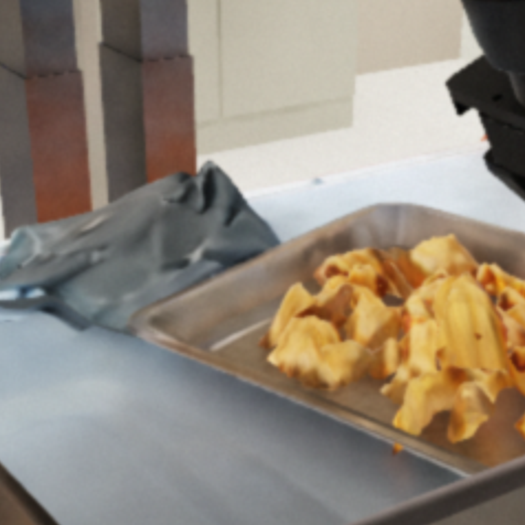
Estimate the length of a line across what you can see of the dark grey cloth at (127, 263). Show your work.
Actual size ≈ 17.8 cm
Endpoints: (2, 308), (260, 217)
Size in pixels = √((260 − 2)² + (308 − 217)²) = 274 px
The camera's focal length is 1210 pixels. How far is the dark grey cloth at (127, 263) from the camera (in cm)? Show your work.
Distance = focal length × actual size / size in pixels = 1210 × 17.8 / 274 = 78.6 cm
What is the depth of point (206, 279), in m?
0.70
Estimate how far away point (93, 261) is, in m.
0.73
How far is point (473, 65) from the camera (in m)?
0.45
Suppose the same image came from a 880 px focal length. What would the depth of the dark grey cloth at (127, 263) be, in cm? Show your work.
Distance = focal length × actual size / size in pixels = 880 × 17.8 / 274 = 57.2 cm
